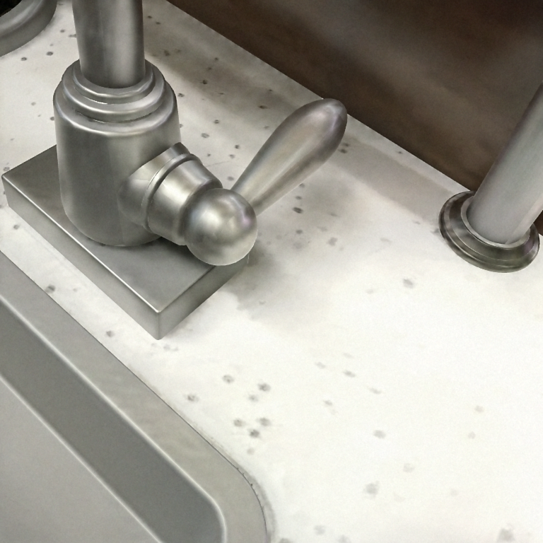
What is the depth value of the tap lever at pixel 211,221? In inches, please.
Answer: 6.9 in
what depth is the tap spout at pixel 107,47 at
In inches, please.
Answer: 6.2 in
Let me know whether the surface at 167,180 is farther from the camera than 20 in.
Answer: No
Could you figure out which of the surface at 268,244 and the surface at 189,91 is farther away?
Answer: The surface at 189,91
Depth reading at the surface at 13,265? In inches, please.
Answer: 8.4 in
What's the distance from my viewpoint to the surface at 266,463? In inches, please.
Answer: 7.3 in
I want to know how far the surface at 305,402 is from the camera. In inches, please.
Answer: 7.9 in
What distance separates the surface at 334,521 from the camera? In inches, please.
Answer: 7.0 in
